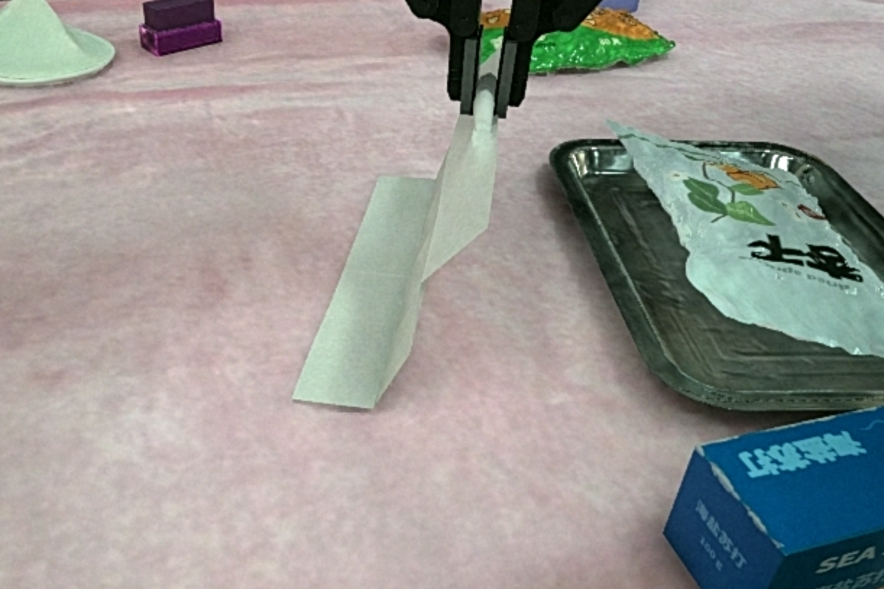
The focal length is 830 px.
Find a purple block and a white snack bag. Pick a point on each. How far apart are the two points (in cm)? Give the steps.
Purple block: at (167, 25), depth ≈ 70.0 cm
White snack bag: at (773, 264), depth ≈ 42.2 cm
Gap in the image plane ≈ 42.5 cm
Depth gap = 70.0 − 42.2 = 27.8 cm
Total distance = √(gap in the image plane² + depth gap²) = √(42.5² + 27.8²) = 50.8 cm
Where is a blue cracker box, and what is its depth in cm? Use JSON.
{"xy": [805, 552], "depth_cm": 26.3}
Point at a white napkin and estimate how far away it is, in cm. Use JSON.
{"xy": [378, 346], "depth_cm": 40.2}
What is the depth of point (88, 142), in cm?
57.3
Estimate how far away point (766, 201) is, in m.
0.46
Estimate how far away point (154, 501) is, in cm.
32.6
